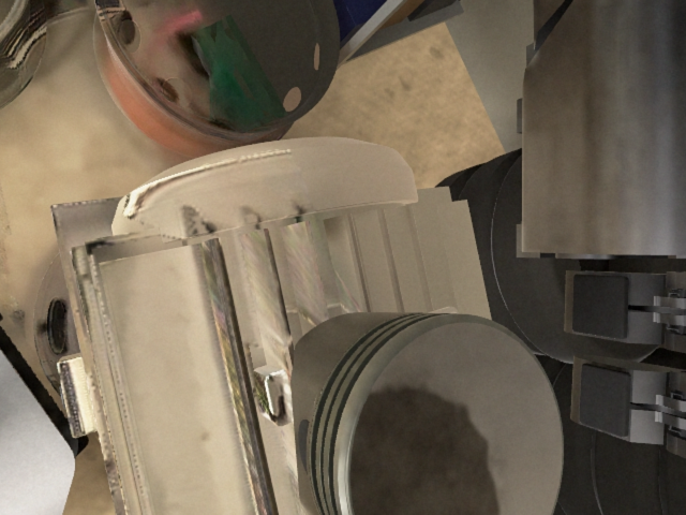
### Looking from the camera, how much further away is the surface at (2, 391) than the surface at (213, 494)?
From the camera, the surface at (2, 391) is more distant than the surface at (213, 494) by 680 millimeters.

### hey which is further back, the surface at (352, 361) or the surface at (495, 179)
Comparing the surface at (495, 179) and the surface at (352, 361), the more distant object is the surface at (495, 179).

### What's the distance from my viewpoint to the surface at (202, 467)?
As far as I can tell, the surface at (202, 467) is 167 millimeters from the camera.

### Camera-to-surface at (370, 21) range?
The surface at (370, 21) lies at roughly 1323 millimeters from the camera.

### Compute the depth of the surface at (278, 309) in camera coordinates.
In this image, the depth of the surface at (278, 309) is roughly 160 millimeters.

